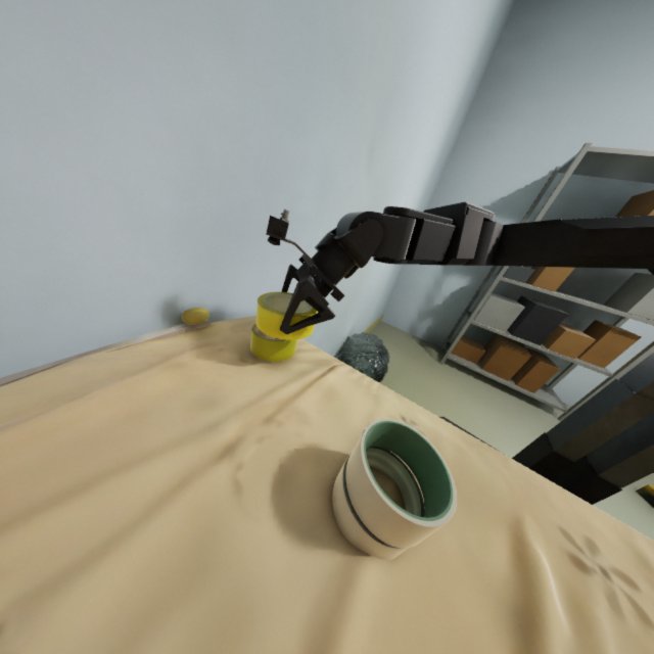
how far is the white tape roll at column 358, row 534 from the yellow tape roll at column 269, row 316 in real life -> 25.2 cm
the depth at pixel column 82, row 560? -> 13.8 cm
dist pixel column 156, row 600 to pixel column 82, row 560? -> 6.1 cm
